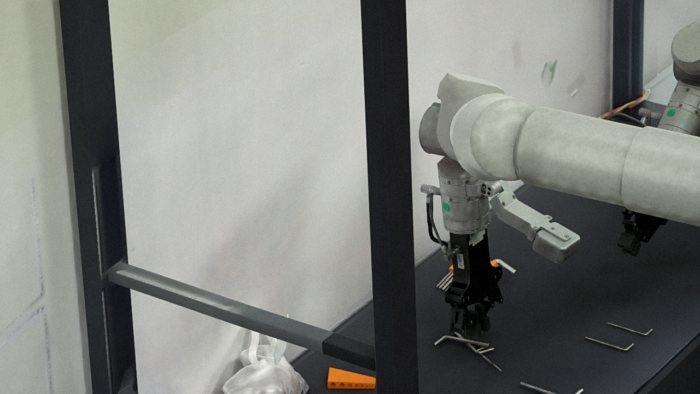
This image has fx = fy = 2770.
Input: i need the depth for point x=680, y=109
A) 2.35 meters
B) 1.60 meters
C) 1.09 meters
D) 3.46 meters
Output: D) 3.46 meters
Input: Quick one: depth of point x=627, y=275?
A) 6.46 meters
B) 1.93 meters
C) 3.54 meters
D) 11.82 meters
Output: C) 3.54 meters
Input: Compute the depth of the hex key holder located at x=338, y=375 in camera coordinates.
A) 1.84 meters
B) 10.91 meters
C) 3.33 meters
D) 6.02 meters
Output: C) 3.33 meters
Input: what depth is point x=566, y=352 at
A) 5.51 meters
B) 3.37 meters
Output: B) 3.37 meters
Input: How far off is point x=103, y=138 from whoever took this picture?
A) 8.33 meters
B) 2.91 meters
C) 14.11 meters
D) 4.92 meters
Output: B) 2.91 meters
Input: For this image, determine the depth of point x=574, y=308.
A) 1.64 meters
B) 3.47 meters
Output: B) 3.47 meters
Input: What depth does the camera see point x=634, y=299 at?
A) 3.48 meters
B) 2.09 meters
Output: A) 3.48 meters
